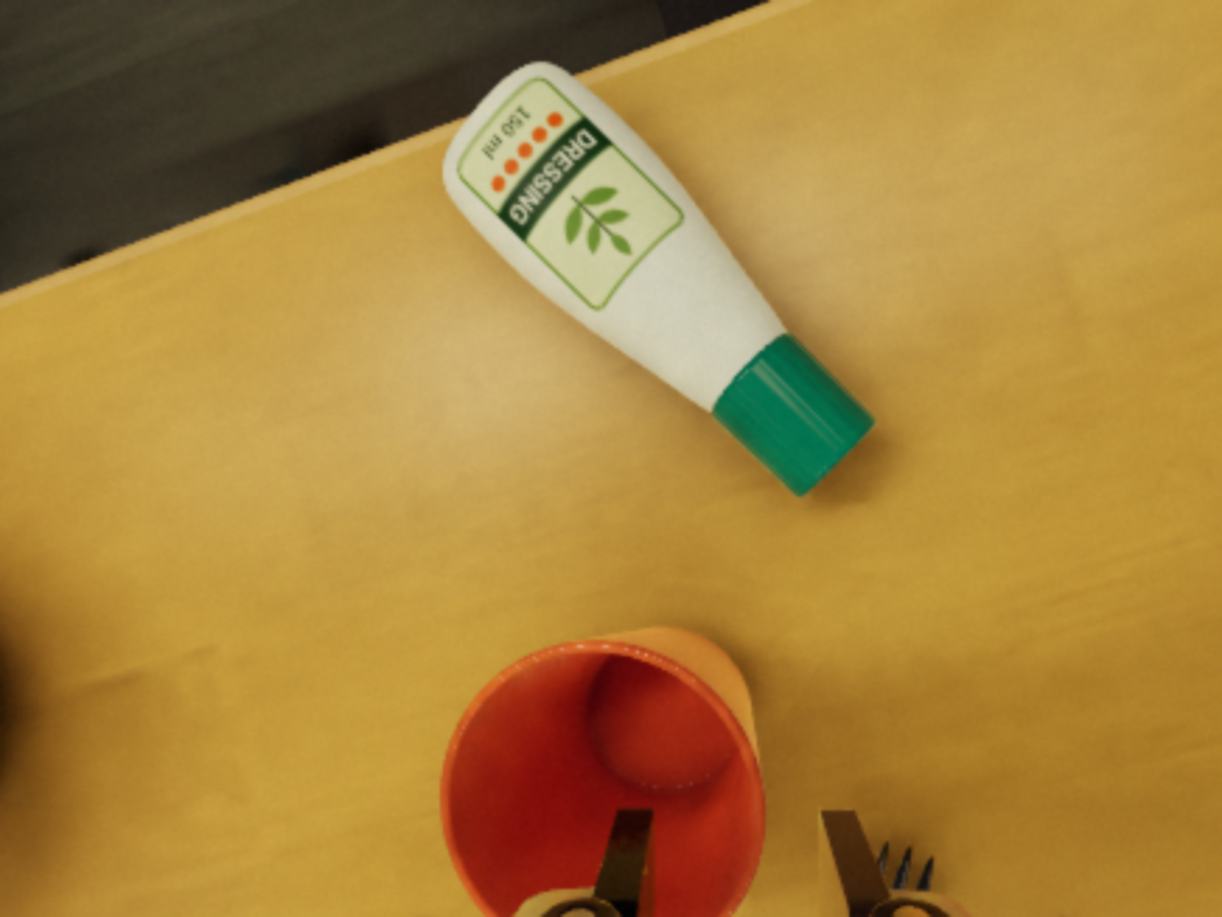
Quick check: the white bottle at 550,189 wider than 0.028m? yes
Okay, and how long is the white bottle at 550,189? ~0.107m
Work out how far the white bottle at 550,189 is from the camera's viewpoint. ~0.227m
